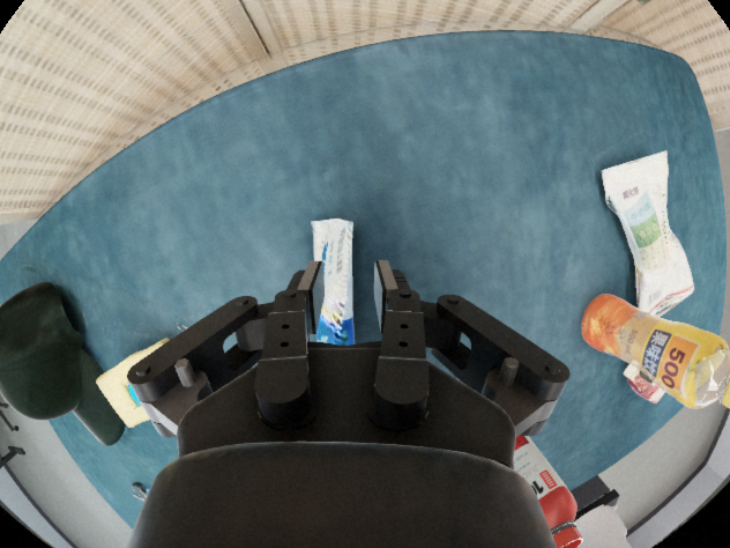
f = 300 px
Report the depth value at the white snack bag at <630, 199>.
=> I'd estimate 9.4 in.
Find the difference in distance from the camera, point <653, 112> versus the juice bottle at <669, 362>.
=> That's about 3.5 in.
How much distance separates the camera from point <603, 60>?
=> I'd estimate 9.1 in.
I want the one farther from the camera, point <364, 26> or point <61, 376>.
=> Point <364, 26> is deeper.
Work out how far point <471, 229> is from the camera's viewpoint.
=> The camera is 10.5 in from point <471, 229>.
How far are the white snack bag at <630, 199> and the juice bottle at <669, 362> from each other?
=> Straight line: 7.3 in.
